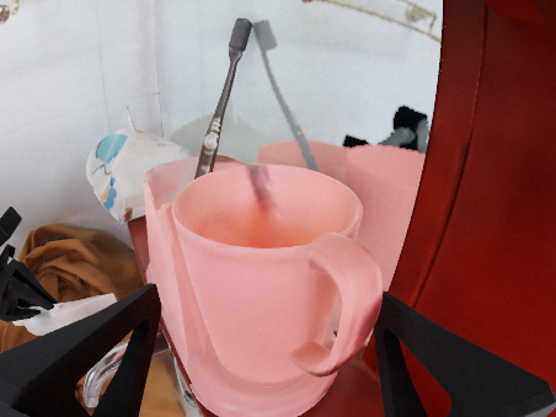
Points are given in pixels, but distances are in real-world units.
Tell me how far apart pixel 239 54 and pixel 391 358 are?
0.209 m

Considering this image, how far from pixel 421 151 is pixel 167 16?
422 millimetres

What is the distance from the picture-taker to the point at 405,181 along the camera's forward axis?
0.415 feet

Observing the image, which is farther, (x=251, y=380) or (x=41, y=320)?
(x=41, y=320)

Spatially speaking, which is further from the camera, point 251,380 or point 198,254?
point 251,380

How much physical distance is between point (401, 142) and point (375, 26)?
0.054 metres

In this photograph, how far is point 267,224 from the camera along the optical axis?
17.7cm

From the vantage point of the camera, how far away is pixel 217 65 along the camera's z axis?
263mm

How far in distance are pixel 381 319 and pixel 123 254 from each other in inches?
22.12

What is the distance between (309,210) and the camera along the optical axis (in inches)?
6.50

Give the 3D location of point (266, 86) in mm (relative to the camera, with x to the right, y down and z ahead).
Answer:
(-7, -87, 203)

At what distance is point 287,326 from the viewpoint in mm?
117

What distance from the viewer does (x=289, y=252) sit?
0.096 m

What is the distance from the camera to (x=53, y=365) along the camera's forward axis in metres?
0.046

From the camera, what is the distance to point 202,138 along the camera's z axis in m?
0.345

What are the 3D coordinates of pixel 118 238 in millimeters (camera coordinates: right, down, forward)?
(-345, 59, 589)
